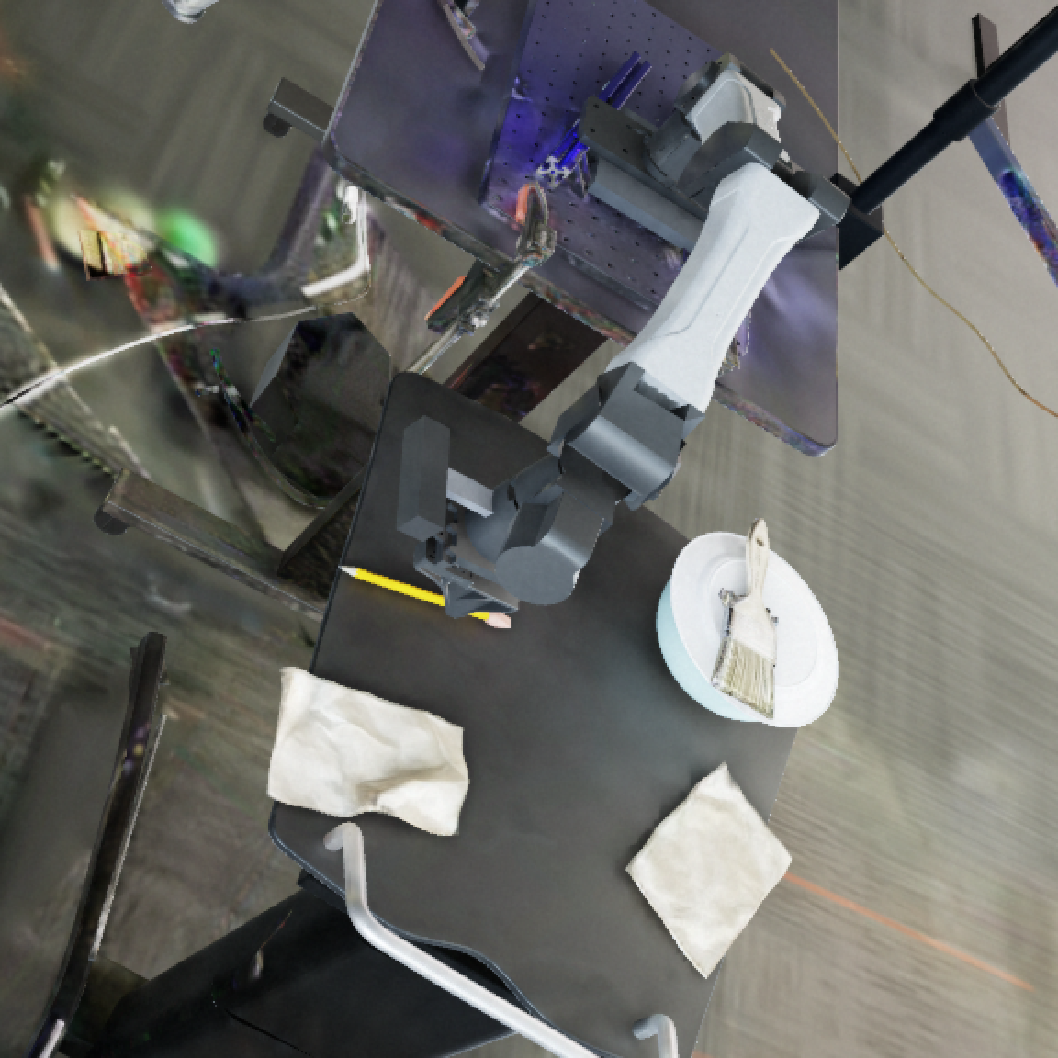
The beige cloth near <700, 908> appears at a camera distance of 1.18 m.
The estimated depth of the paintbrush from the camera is 1.23 m.
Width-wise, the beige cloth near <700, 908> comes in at 0.11 m.
